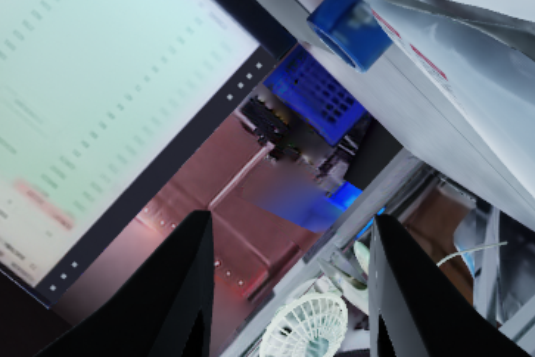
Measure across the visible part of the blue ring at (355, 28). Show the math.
Real span ≈ 7.4 cm
Edge pixels: (322, 0), (379, 57)
Span in pixels = √((379 − 322)² + (57 − 0)²) = 81 px
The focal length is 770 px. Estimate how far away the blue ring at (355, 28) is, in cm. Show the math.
Depth = focal length × real span ÷ span in pixels = 770 × 7.4 ÷ 81 = 70.3 cm
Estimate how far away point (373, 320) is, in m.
0.112
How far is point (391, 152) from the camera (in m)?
1.784
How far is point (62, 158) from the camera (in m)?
0.681
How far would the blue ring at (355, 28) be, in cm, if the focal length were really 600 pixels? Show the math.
Depth = focal length × real span ÷ span in pixels = 600 × 7.4 ÷ 81 = 54.8 cm
